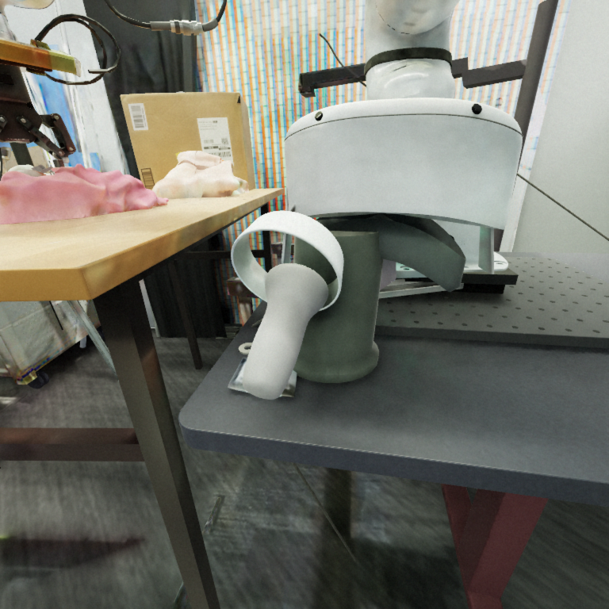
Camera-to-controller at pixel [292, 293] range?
20.1 cm.

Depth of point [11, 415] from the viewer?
129.8 cm.

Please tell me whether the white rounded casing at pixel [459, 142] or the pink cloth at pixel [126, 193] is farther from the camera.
The pink cloth.

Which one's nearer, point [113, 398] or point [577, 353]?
Point [577, 353].

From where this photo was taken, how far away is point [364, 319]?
25.8 cm.

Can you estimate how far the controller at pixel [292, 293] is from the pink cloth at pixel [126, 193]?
46.2 cm.

